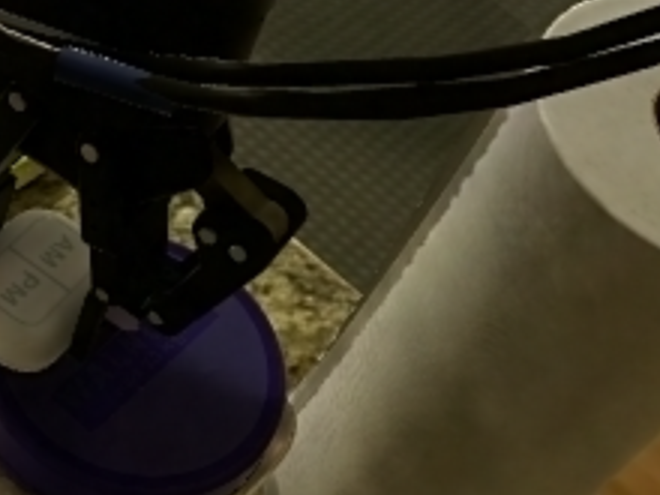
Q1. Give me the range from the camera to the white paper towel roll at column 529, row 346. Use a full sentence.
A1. The depth of the white paper towel roll at column 529, row 346 is 0.512 meters.

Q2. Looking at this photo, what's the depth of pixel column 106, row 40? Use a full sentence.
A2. Relative to the camera, pixel column 106, row 40 sits at a depth of 0.333 meters.

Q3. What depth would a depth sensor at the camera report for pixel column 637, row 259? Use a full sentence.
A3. The range from the camera to pixel column 637, row 259 is 0.467 meters.

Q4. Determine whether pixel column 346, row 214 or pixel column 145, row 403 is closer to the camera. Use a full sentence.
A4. Of pixel column 346, row 214 and pixel column 145, row 403, the shallower in depth is pixel column 145, row 403.

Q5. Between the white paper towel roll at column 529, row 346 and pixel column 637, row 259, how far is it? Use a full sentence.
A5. As the crow flies, pixel column 637, row 259 to the white paper towel roll at column 529, row 346 is 0.061 meters.

